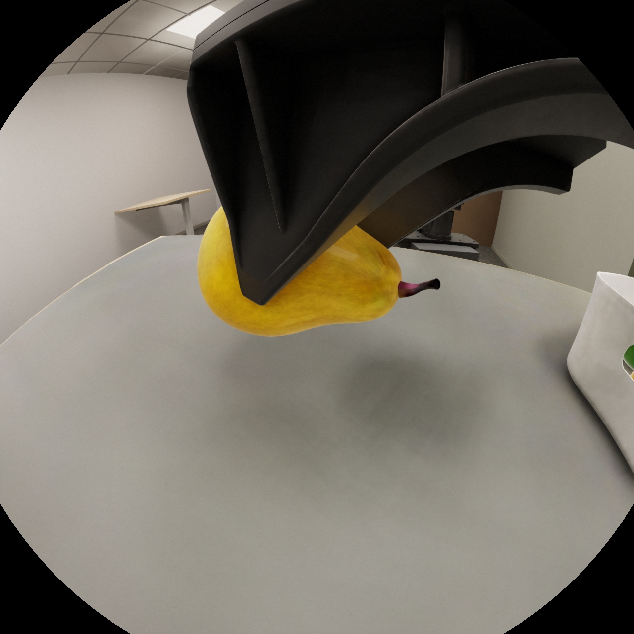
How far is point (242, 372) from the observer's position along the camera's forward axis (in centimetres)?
17.3

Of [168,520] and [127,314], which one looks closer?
[168,520]

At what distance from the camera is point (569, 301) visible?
26.1 cm

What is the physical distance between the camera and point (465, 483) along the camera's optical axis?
0.099 metres

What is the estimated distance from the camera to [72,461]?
0.300ft

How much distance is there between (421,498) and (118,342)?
0.904 feet

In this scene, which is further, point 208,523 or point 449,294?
point 449,294

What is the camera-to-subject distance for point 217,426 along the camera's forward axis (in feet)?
0.442

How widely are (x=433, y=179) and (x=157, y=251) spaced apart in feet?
1.641

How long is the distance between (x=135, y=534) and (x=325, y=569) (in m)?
0.095

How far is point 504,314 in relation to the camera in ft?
0.760

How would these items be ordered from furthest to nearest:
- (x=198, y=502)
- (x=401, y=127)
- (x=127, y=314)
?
1. (x=127, y=314)
2. (x=198, y=502)
3. (x=401, y=127)

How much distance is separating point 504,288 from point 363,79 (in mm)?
358

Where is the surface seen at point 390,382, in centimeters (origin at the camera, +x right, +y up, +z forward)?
(5.0, -4.5, 16.4)

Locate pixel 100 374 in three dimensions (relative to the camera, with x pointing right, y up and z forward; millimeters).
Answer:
(-188, -50, 160)

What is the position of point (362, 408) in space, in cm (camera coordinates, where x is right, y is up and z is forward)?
(2.8, -5.6, 14.8)

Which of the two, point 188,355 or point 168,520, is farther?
point 188,355

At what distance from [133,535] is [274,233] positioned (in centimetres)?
15.6

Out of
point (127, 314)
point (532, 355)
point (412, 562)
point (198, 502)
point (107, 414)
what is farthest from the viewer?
point (127, 314)

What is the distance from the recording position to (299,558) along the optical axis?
0.075 metres

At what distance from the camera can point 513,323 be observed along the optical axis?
0.217 meters

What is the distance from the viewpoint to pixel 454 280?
300mm

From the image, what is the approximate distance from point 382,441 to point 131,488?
0.148 m
